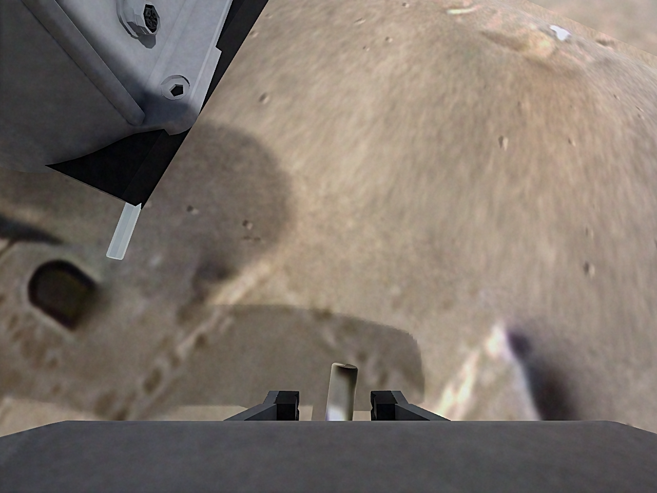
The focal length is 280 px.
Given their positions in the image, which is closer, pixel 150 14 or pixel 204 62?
pixel 150 14

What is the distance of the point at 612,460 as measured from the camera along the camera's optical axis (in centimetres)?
7.0

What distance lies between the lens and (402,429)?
0.08 metres

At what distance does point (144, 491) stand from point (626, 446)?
12.4cm

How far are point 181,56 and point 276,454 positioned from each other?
0.676ft

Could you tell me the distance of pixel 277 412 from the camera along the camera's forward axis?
121mm

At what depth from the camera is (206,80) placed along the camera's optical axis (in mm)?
168

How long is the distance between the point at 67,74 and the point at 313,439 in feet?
0.58

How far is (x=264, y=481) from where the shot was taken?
0.06 metres

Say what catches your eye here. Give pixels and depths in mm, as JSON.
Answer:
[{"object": "short shiny metal cylinder", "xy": [344, 382], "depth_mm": 137}]

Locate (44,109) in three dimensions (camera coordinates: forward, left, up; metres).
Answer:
(0.130, 0.134, 0.064)

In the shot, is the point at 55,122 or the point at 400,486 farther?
the point at 55,122

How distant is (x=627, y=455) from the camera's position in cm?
7.2

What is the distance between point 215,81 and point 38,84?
9.0 cm

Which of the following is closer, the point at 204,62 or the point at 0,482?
the point at 0,482

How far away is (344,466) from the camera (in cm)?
6.8

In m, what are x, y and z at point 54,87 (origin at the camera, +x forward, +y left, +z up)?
(0.123, 0.123, 0.071)

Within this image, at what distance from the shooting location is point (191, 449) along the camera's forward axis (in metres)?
0.07
